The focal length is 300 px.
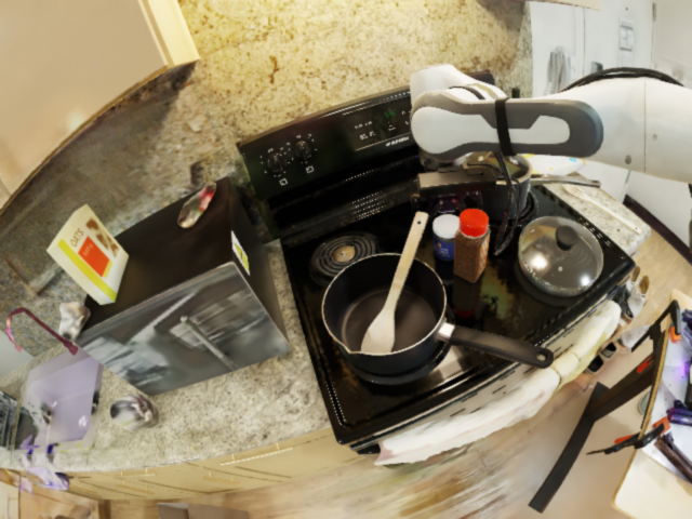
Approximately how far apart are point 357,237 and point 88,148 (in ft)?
2.559

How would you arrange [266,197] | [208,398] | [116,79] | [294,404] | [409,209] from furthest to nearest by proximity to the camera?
[409,209], [266,197], [208,398], [294,404], [116,79]

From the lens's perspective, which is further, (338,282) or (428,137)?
(338,282)

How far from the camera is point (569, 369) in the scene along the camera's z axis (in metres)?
0.444

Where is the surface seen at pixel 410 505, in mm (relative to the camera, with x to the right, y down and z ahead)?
(269, 1029, 928)

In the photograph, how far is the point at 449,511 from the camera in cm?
86.4

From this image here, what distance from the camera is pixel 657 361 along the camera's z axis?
422mm

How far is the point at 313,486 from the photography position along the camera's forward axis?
1.073 m

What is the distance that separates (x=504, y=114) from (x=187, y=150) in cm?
72.3

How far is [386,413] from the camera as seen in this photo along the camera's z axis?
0.444m

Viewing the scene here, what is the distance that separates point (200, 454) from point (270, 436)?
18.1cm

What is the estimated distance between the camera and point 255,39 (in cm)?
54.6

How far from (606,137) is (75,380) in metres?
1.654

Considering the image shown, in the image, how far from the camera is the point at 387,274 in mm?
588

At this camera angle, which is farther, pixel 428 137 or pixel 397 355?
pixel 397 355

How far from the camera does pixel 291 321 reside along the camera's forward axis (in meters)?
0.697

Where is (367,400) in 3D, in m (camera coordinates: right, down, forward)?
(0.036, 0.243, 0.473)
